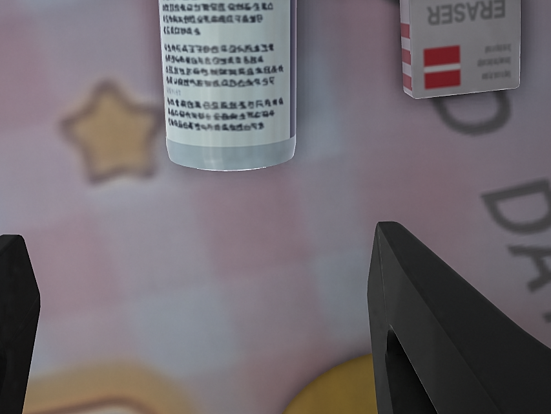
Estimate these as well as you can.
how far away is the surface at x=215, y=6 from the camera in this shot Close to 13.1 cm.
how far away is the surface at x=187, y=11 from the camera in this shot Close to 13.3 cm.
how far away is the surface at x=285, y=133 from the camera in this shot Close to 14.6 cm.
